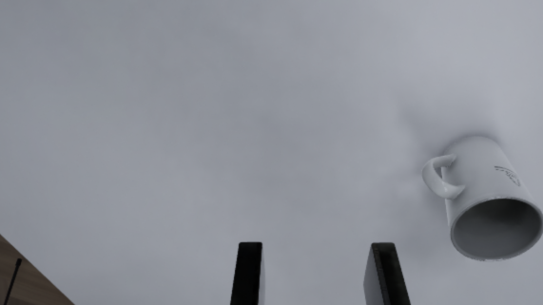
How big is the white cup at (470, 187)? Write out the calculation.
Physical size ≈ 14.0 cm
Edges: (446, 150), (515, 256)
Size in pixels = √((515 − 446)² + (256 − 150)²) = 126 px
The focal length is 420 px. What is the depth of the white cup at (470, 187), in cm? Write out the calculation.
Depth = focal length × physical size ÷ size in pixels = 420 × 14.0 ÷ 126 = 46.7 cm
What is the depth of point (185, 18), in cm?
44.4
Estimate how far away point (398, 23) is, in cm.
41.8
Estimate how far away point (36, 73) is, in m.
0.509
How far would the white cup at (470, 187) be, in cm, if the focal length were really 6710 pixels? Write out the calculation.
Depth = focal length × physical size ÷ size in pixels = 6710 × 14.0 ÷ 126 = 745.6 cm
